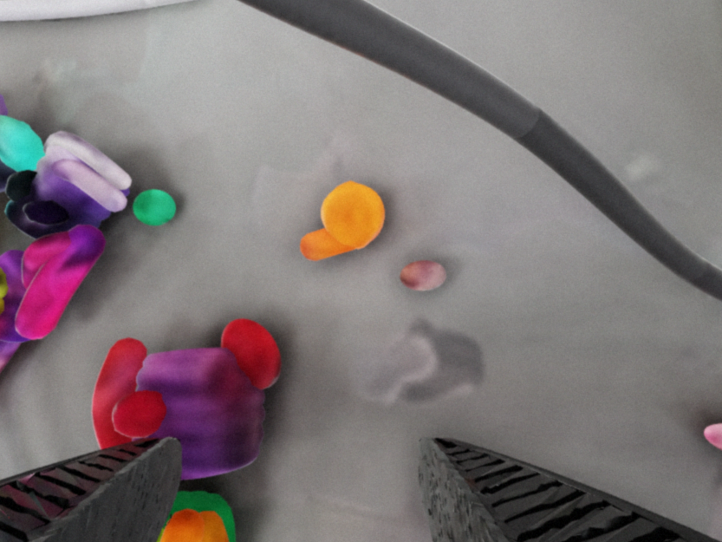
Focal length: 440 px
Question: please estimate depth for point (x=263, y=160)
Answer: 12.9 centimetres.

Question: Estimate the distance from the camera to the orange disc at (x=354, y=223).
Answer: 10.2 centimetres.

Question: Which one is closer up, point (x=231, y=79) or point (x=234, y=358)?
Answer: Point (x=234, y=358).

Question: Distance, point (x=500, y=21) to the orange disc at (x=354, y=223)?
Answer: 7.7 centimetres.

Question: Order point (x=601, y=534) and point (x=218, y=133) by distance to the camera: which is closest?
Answer: Point (x=601, y=534).

Question: Does point (x=500, y=21) lie beyond 23 centimetres of the camera? True or false?
Answer: False.

